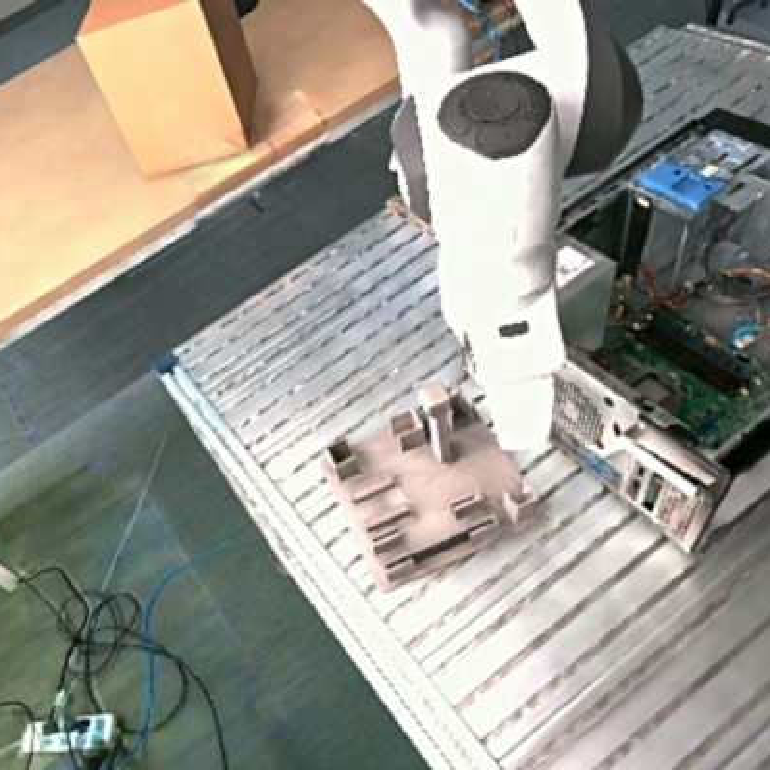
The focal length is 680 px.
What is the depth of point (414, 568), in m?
0.791
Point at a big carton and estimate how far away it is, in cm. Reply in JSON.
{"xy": [185, 106], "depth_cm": 146.9}
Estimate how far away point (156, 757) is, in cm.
160.3
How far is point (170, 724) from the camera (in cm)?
163.9
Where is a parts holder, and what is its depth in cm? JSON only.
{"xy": [434, 462], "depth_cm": 87.3}
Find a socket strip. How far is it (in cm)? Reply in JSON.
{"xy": [45, 740], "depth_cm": 166.3}
